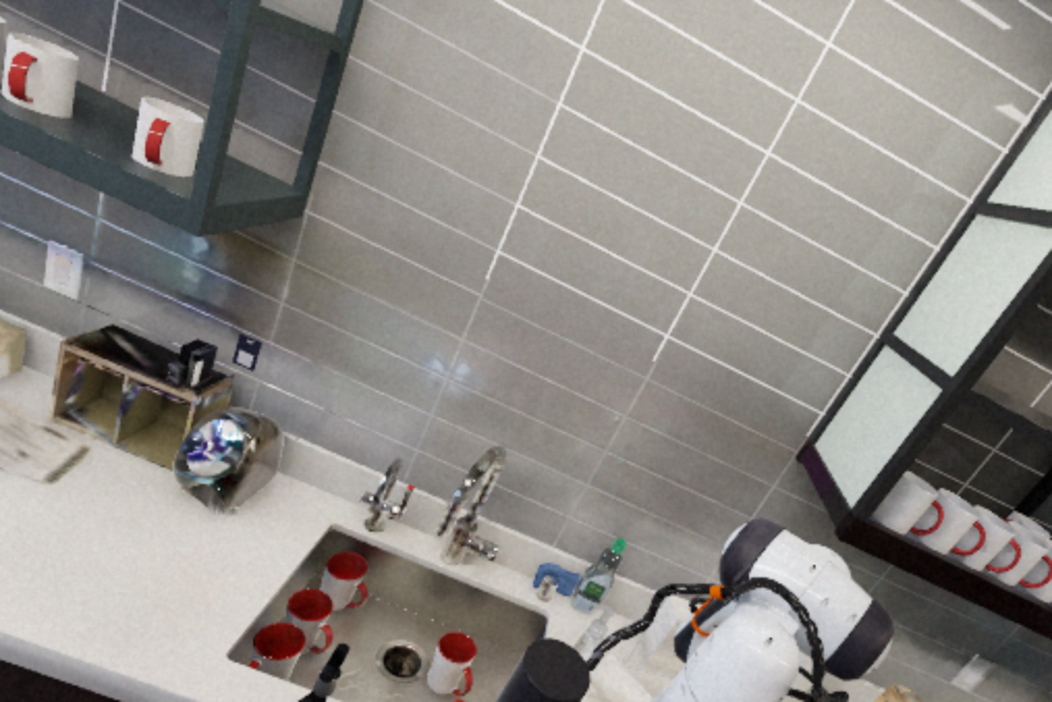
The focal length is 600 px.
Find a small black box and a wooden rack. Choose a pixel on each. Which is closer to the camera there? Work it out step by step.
Small black box: at (196, 370), depth ~ 124.5 cm
Wooden rack: at (148, 418), depth ~ 137.0 cm
Comparison: 124.5 < 137.0
Closer to the camera: small black box
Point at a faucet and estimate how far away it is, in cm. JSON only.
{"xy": [453, 507], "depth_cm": 118.5}
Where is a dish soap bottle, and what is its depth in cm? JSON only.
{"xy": [594, 588], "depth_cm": 149.9}
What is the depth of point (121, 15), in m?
1.120
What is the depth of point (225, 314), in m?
1.332
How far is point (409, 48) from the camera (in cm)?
112.7
